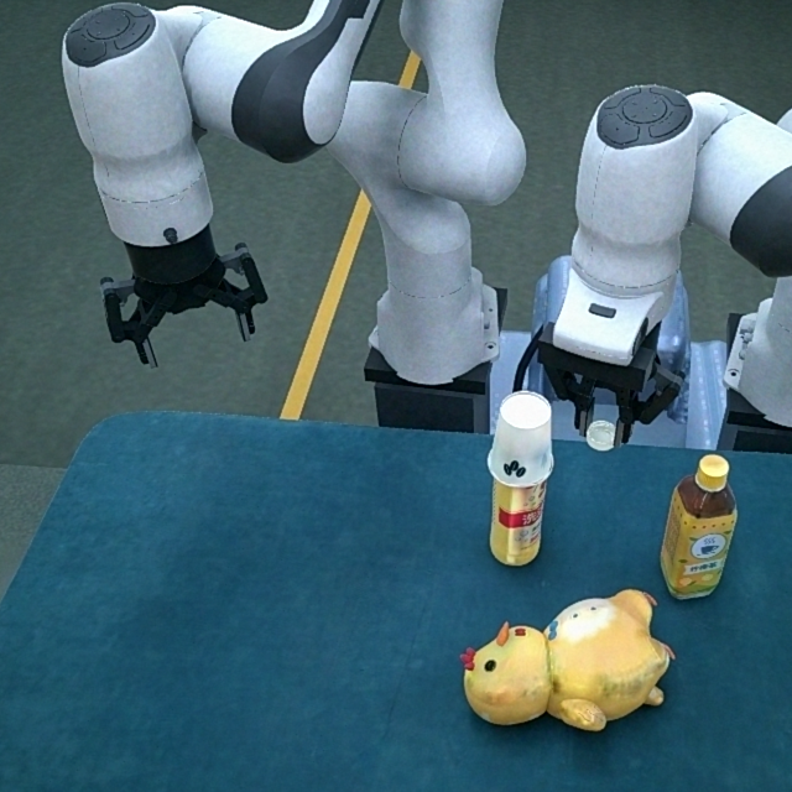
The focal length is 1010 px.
1. Before I do anything, I need to know how wide the paper cup is.
~60 millimetres.
2. Quick question, how long is the paper cup?
~102 millimetres.
3. For the log: distance between the paper cup located at (x=527, y=433) and the yellow plush toy located at (x=590, y=661)?
~233 millimetres.
4. Give the depth of the paper cup relative to the camera.
~1031 millimetres.
